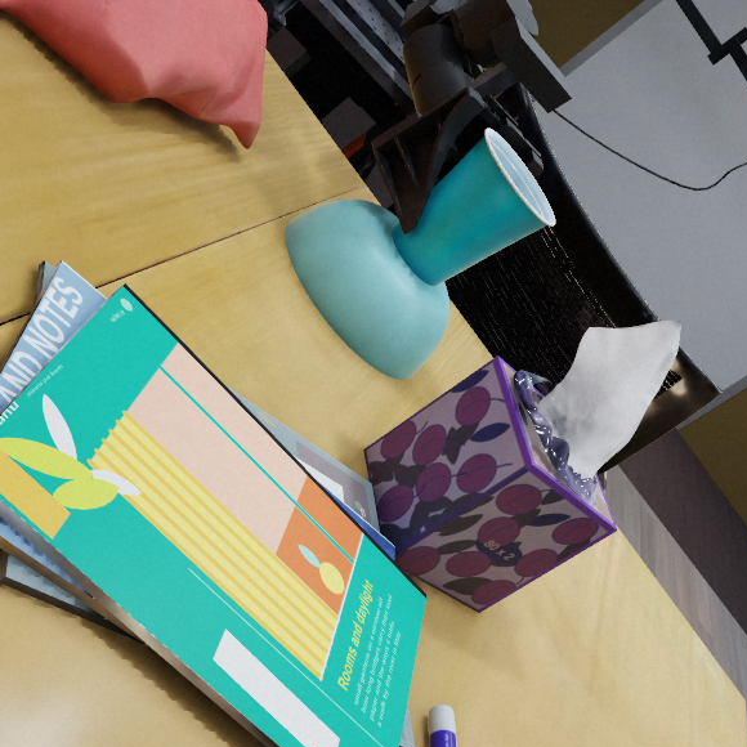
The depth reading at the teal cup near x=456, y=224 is eighty-eight centimetres.
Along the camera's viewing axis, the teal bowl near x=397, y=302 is eighty-nine centimetres out.
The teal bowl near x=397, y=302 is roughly eight centimetres across.
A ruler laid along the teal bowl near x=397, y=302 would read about sixteen centimetres.
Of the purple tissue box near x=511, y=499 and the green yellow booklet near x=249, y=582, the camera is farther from the purple tissue box.
